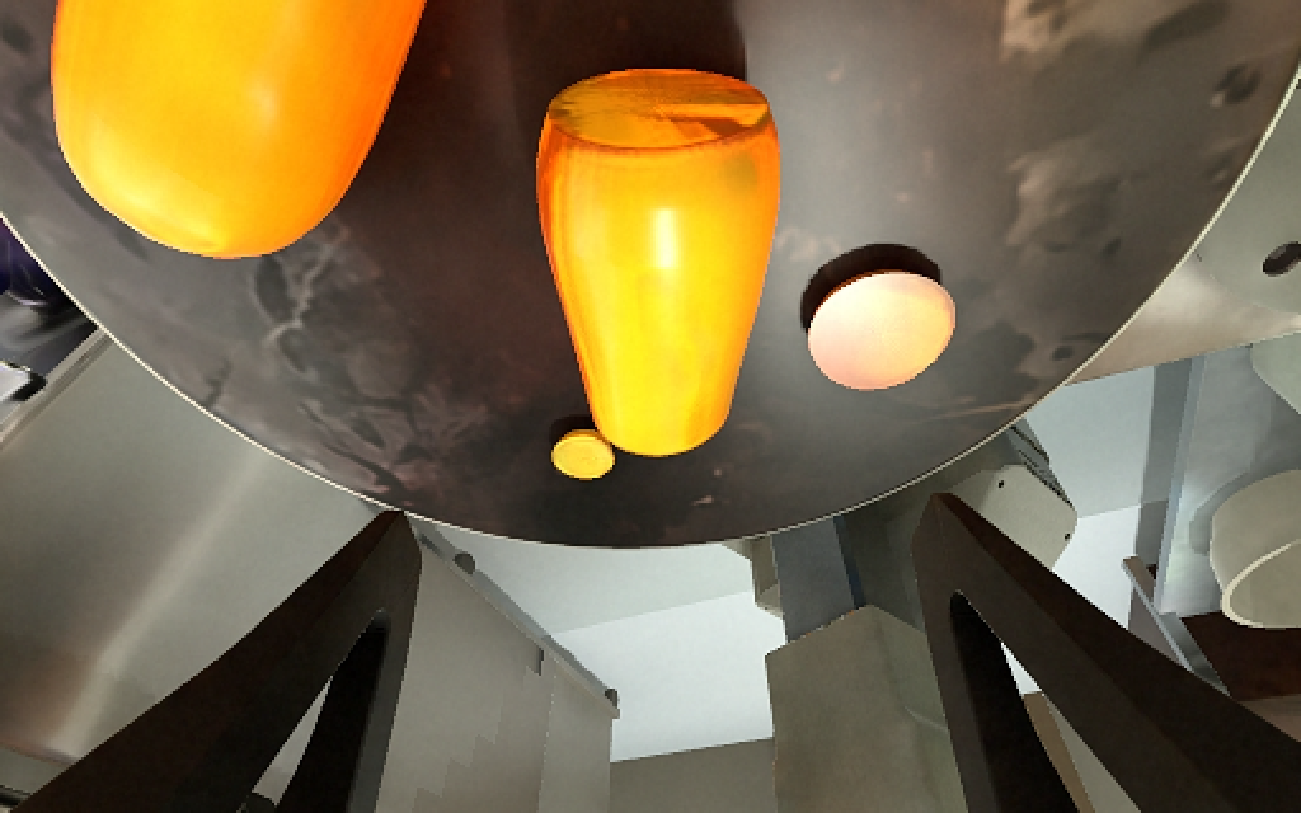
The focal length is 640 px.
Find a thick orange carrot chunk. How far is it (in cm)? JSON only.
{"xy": [682, 273], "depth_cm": 13.9}
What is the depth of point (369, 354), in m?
0.222
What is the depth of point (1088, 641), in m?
0.068
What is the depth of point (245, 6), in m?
0.109
